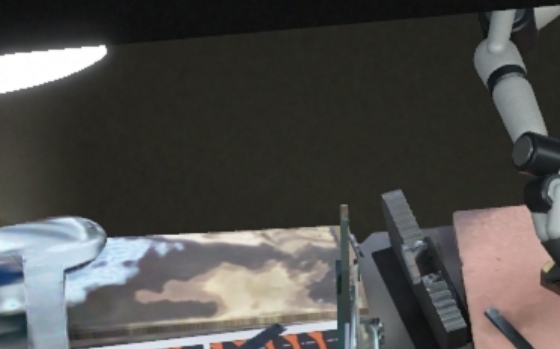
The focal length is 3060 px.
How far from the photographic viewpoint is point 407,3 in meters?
2.849

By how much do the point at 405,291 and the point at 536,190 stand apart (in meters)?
0.340

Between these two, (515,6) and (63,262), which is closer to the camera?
(515,6)

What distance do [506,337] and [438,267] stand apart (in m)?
0.188

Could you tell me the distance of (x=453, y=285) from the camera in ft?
15.864

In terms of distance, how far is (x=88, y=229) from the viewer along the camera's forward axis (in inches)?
191.10

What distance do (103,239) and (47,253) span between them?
93 mm

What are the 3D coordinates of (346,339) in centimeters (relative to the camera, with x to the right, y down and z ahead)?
(9.9, 24.3, 451.0)

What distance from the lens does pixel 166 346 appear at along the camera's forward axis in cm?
478.2

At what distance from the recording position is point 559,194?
15.032 ft

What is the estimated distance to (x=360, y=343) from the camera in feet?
15.280

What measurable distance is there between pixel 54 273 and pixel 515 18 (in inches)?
32.45

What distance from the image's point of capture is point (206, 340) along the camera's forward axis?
4.787 metres

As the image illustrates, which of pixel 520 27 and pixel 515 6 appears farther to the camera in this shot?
pixel 520 27

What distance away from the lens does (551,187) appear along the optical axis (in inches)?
180.64

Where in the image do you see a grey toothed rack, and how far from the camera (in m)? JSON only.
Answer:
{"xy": [413, 265], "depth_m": 4.765}

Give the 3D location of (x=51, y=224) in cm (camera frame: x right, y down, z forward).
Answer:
(-36.3, 8.0, 485.8)
